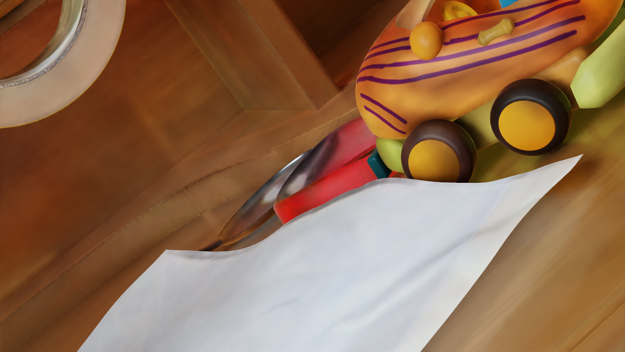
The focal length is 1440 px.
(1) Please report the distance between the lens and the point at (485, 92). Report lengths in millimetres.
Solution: 529
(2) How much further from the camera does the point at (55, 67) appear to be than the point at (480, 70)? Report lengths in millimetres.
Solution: 101
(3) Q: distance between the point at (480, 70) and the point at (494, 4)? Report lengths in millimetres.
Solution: 54
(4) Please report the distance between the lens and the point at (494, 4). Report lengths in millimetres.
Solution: 569
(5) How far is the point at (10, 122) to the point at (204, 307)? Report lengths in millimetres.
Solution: 117
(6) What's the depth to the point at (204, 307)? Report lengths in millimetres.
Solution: 602
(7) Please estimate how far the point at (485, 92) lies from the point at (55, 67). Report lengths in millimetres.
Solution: 201
